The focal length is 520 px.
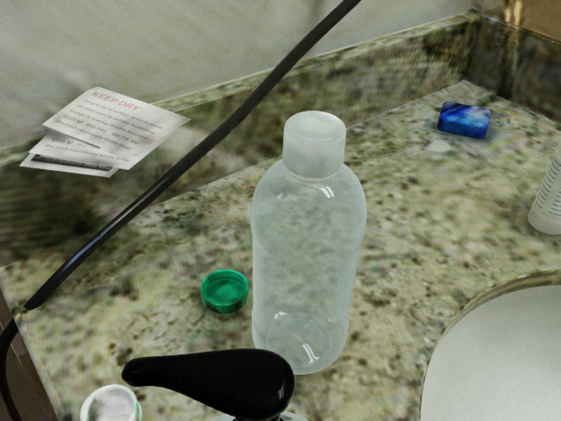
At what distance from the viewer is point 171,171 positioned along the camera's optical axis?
354 millimetres

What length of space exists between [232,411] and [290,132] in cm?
14.6

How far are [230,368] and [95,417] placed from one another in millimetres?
217

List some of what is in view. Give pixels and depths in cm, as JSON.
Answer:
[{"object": "black power cord", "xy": [50, 284], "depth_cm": 35.2}, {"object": "clear bottle", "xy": [286, 222], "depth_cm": 24.1}, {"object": "blue box", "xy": [468, 123], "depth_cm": 52.6}]

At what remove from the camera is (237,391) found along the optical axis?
10.8 centimetres

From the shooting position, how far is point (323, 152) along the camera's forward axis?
0.748 ft

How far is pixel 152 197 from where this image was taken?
353mm

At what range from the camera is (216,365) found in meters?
0.112

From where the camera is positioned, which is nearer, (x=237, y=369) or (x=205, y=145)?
(x=237, y=369)

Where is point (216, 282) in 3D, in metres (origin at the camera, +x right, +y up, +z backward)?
(-0.046, -0.052, -0.372)

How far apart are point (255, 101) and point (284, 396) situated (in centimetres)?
27.3

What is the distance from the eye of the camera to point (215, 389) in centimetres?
10.8

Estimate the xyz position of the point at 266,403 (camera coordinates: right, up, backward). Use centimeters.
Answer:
(-0.3, -4.0, -10.6)

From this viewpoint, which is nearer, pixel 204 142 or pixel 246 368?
pixel 246 368

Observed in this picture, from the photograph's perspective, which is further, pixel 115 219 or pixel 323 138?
pixel 115 219

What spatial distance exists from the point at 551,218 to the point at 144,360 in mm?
387

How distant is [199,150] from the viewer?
354mm

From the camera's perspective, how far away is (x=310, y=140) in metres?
0.225
